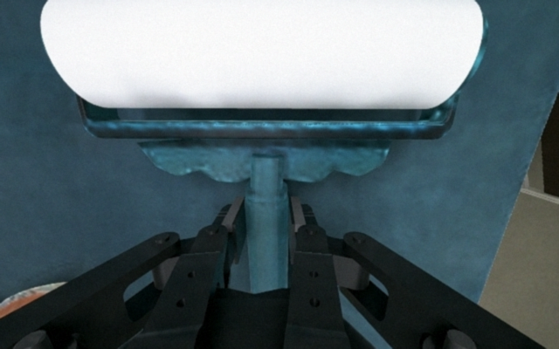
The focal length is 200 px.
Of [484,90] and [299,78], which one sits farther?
[484,90]

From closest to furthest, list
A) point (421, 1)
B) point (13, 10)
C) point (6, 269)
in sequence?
point (421, 1) → point (13, 10) → point (6, 269)

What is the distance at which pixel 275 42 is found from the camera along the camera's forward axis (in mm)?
71

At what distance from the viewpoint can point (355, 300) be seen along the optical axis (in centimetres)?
7.8

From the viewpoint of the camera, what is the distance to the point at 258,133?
9.4 cm

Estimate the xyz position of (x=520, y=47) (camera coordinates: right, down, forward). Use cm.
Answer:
(13.8, -7.3, 11.7)

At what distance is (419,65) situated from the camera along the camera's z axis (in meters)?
0.075

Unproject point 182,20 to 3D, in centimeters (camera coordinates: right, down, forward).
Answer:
(-3.3, -5.3, 7.1)

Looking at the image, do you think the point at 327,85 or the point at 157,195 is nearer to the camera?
the point at 327,85

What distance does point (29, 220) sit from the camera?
0.520 feet

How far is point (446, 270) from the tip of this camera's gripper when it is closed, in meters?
0.152

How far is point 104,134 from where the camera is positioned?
0.310ft

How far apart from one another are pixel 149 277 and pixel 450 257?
0.242 m

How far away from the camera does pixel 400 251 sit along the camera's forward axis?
0.157 meters

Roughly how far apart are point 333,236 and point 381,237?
0.036 m

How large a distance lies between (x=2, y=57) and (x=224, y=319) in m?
0.205

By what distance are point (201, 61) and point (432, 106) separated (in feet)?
0.324

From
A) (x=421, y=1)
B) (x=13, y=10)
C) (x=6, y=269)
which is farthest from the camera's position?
(x=6, y=269)

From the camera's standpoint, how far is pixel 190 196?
14.9 cm

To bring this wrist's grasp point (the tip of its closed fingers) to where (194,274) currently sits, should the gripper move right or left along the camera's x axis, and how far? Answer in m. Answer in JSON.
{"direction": "left", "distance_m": 0.017}

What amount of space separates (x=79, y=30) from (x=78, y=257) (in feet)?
0.592

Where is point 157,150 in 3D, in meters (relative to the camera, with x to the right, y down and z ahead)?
(-0.064, -0.013, 0.108)

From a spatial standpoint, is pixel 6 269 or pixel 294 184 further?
pixel 6 269

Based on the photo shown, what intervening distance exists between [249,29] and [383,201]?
0.133 m

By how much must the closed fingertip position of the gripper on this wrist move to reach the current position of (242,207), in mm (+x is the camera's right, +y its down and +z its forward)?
(-13, -7, -14)

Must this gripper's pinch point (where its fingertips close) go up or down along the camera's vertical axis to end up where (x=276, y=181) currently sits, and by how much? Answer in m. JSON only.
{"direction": "up", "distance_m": 0.021}

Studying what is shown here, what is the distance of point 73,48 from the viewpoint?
7.2cm
